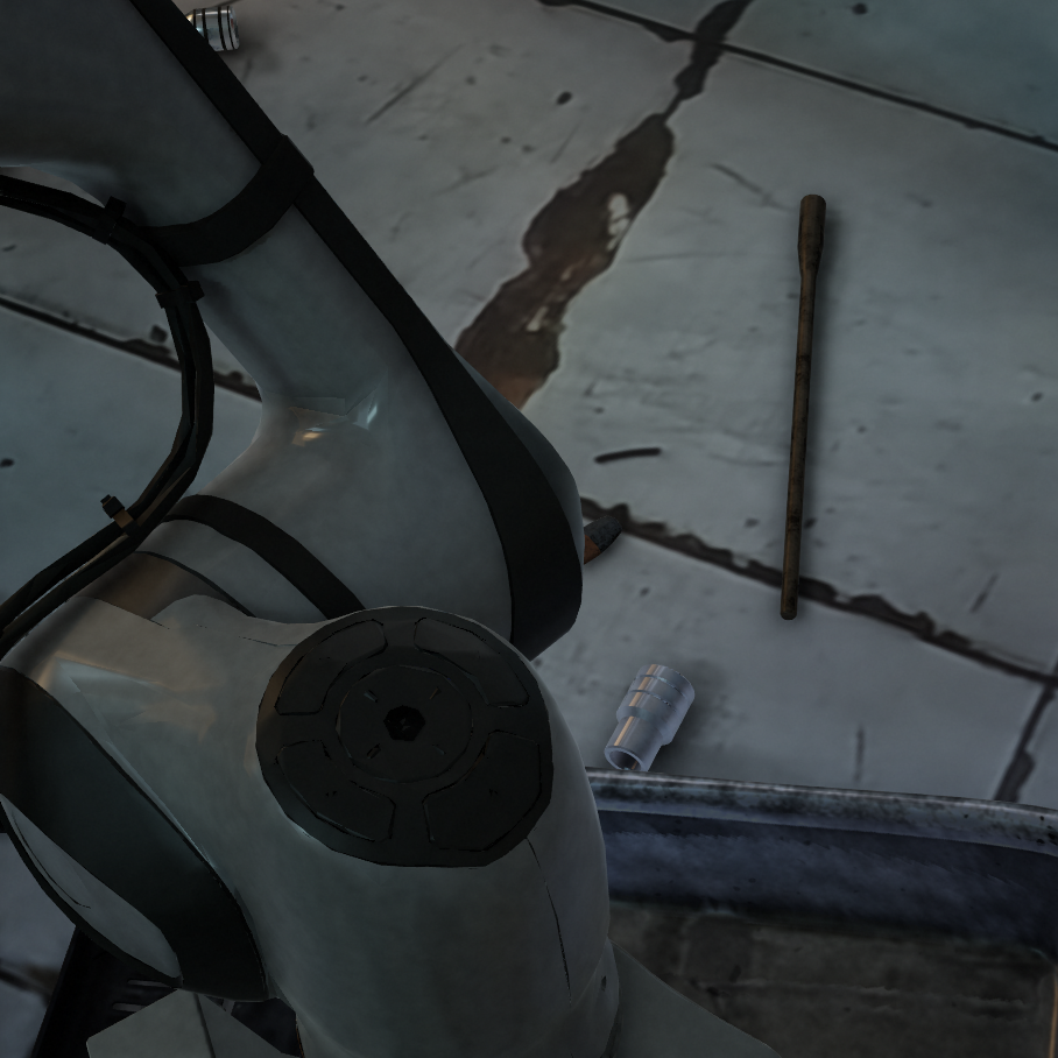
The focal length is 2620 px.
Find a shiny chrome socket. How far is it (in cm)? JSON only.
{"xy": [658, 695], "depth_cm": 108.5}
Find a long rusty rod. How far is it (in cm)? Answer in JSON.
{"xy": [812, 240], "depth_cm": 125.8}
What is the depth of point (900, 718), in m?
1.107
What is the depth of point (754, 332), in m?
1.241
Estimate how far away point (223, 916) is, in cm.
64.8
